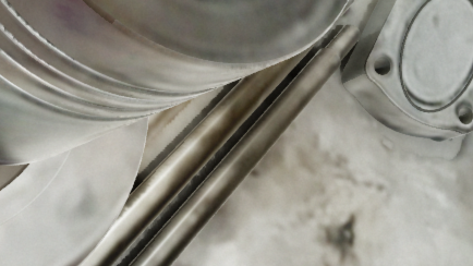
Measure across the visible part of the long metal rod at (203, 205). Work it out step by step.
Physical size ≈ 1.2 cm
Edge pixels: (191, 195), (214, 215)
Size in the image = √((214 − 191)² + (215 − 195)²) = 30 px
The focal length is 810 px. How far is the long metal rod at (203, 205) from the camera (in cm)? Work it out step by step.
Depth = focal length × physical size / size in the image = 810 × 1.2 / 30 = 32.4 cm
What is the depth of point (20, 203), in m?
0.253
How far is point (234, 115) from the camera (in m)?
0.335
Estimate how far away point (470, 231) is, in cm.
40.2
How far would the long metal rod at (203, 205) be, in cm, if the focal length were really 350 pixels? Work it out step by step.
Depth = focal length × physical size / size in the image = 350 × 1.2 / 30 = 14.0 cm
